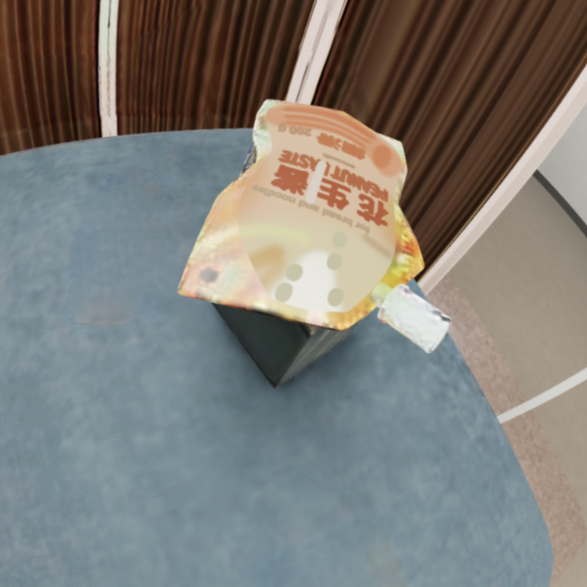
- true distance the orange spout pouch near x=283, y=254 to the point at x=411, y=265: 2.6 inches
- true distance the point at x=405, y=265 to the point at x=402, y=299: 1.3 inches
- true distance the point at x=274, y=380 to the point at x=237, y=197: 6.1 inches
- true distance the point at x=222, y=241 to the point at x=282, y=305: 1.5 inches
